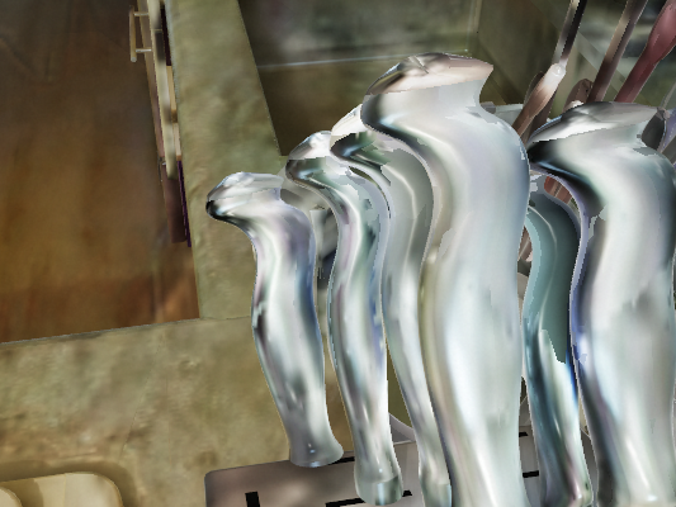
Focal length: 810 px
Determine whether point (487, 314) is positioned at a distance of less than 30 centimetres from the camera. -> Yes
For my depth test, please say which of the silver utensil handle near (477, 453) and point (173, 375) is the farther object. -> Point (173, 375)
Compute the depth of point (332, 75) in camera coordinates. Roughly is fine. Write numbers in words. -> One hundred twenty-five centimetres
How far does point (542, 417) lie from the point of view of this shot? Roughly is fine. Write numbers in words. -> Twenty-three centimetres
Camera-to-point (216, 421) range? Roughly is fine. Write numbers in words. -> Fifty-one centimetres
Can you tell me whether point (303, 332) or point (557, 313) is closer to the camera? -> Point (557, 313)
